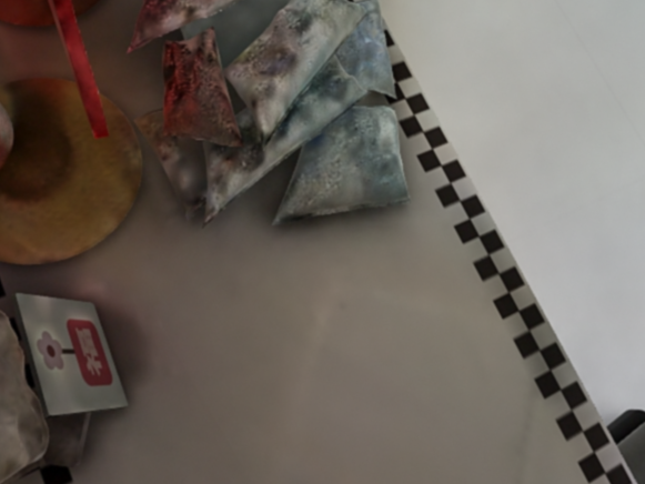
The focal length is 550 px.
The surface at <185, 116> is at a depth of 298 millimetres.
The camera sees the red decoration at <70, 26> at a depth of 271 millimetres.
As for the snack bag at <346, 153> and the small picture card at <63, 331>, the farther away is the snack bag.
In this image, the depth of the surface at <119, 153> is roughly 335 millimetres.
